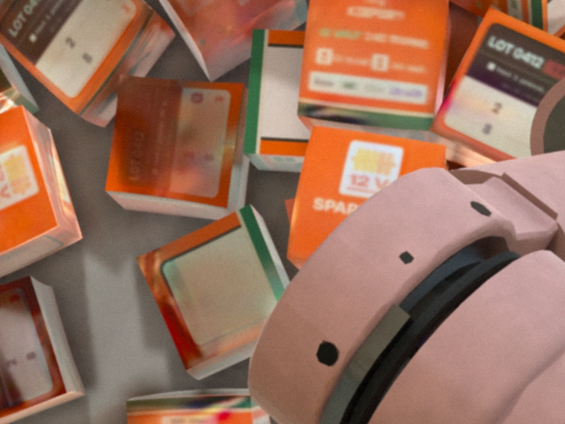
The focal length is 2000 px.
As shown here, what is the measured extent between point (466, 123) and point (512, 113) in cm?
1.6

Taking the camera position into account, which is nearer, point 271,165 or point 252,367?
point 252,367

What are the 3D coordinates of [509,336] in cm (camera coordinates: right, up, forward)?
(3.8, -2.1, 33.5)

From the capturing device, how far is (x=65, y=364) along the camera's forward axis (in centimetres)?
78.0

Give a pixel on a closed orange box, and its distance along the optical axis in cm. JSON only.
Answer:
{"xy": [217, 260], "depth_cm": 75.6}

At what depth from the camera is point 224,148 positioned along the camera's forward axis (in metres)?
0.760

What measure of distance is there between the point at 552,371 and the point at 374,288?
34 millimetres

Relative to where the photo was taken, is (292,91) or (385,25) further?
(292,91)

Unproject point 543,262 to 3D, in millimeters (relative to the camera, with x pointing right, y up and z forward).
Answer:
(46, -9, 349)

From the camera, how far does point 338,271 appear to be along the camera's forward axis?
1.128ft

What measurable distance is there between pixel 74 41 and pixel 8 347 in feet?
0.394

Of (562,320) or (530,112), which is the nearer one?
(562,320)

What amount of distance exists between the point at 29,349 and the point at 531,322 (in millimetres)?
447

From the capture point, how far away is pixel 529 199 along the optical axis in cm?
39.0

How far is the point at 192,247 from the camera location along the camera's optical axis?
0.758m

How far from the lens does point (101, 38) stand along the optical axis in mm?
769

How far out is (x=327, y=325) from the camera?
34.3 centimetres

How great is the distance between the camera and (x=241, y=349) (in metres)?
0.761
